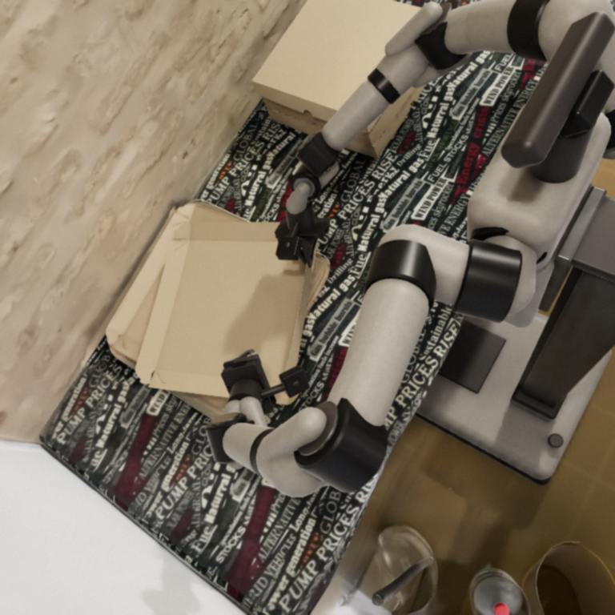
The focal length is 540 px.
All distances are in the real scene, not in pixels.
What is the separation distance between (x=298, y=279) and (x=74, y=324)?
0.56 meters

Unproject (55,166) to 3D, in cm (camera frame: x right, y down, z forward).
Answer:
(-50.0, -28.1, 107.3)

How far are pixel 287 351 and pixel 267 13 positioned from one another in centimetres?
89.2

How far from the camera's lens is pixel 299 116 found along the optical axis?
1.38m

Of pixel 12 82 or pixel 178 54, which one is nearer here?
pixel 12 82

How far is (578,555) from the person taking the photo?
1465mm

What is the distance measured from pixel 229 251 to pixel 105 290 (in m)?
0.34

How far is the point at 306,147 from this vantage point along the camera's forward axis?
0.96 meters

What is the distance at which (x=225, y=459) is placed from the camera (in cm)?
79.0

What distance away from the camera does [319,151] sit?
0.96 meters

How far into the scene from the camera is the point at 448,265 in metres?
0.65

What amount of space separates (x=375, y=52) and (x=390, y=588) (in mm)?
1202

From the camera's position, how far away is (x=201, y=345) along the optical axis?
47.04 inches

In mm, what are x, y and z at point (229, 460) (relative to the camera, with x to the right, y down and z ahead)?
(-114, 223, 789)

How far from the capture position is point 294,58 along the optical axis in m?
1.34

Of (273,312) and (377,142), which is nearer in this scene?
(273,312)

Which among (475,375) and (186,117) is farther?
(475,375)

